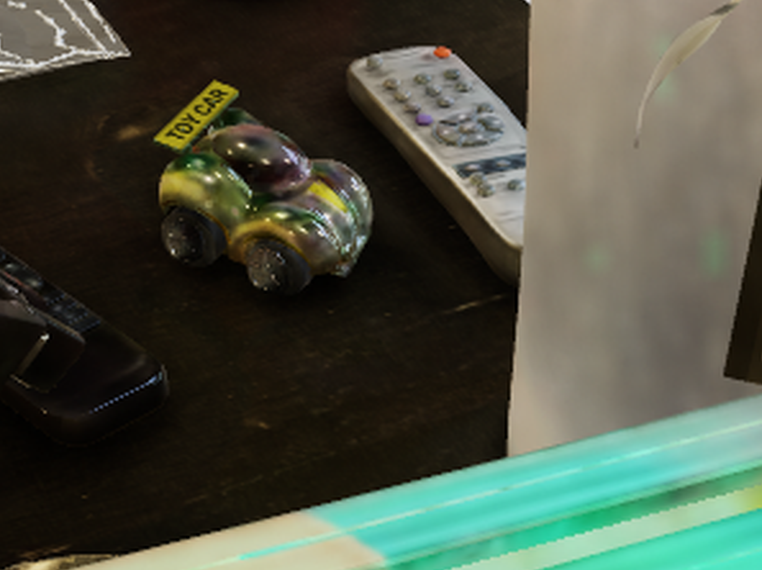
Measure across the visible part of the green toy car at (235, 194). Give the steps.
Real size ≈ 9.0 cm
Edge pixels: (154, 138), (350, 274)
Apparent size = √((350 − 154)² + (274 − 138)²) = 239 px
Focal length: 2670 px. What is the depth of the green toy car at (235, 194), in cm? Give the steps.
Distance from the camera = focal length × real size ÷ apparent size = 2670 × 9.0 ÷ 239 = 100.5 cm
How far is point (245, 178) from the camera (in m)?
0.99
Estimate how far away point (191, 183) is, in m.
0.99
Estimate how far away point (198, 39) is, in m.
1.15
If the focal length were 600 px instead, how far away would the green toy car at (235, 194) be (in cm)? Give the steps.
Distance from the camera = focal length × real size ÷ apparent size = 600 × 9.0 ÷ 239 = 22.6 cm
